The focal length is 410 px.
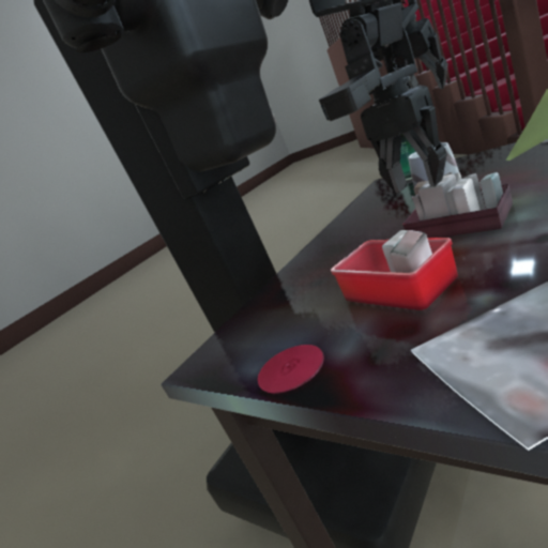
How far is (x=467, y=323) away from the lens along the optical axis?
0.45m

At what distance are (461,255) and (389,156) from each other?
17.8 cm

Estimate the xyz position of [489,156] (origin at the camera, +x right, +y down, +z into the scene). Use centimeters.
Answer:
(50.6, -27.5, 97.4)

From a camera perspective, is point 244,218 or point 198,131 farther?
point 244,218

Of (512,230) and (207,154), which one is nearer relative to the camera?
(512,230)

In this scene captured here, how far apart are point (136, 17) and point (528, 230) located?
2.153ft

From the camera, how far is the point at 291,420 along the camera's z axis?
47.0 centimetres

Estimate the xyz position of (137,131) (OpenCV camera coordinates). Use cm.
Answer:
(-28.8, -30.1, 87.4)

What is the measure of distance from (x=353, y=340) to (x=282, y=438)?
2.494 ft

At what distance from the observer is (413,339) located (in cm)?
47.4

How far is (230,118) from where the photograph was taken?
2.434ft

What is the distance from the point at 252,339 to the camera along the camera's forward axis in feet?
2.10

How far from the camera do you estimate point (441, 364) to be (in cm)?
41.0

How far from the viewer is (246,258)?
3.268 feet

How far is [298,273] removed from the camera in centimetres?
81.2
